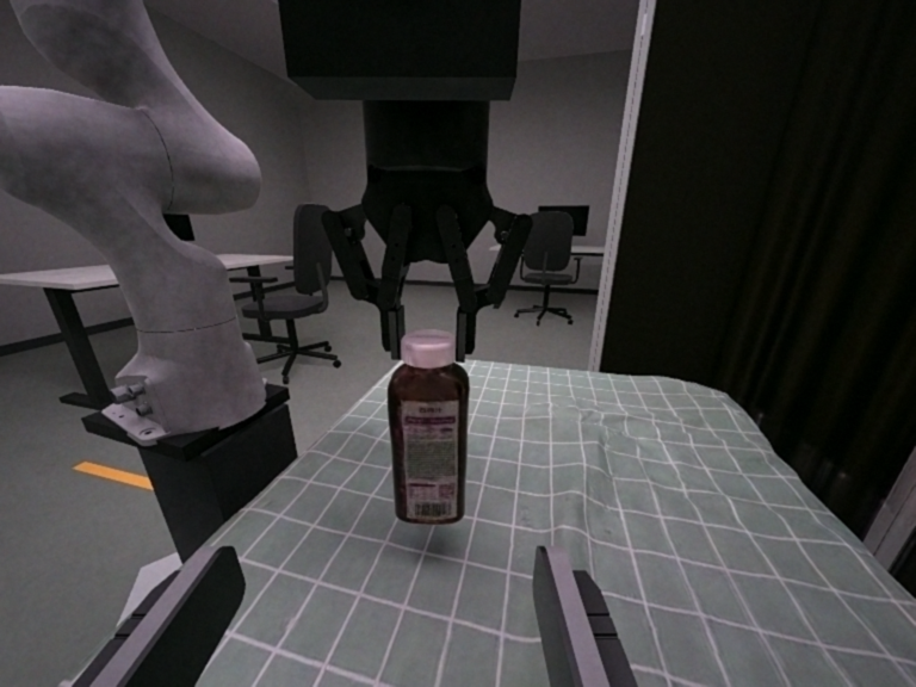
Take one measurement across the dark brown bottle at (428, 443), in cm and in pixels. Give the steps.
Physical size ≈ 5.9 cm
Edges: (391, 443), (467, 443)
Size in pixels = 467 − 391 = 76 px
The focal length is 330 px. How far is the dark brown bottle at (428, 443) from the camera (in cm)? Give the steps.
Depth = focal length × physical size ÷ size in pixels = 330 × 5.9 ÷ 76 = 25.6 cm
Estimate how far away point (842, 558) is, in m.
0.295
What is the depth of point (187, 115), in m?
0.389
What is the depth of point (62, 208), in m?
0.327
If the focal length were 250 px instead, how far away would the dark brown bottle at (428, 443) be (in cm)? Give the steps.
Depth = focal length × physical size ÷ size in pixels = 250 × 5.9 ÷ 76 = 19.4 cm
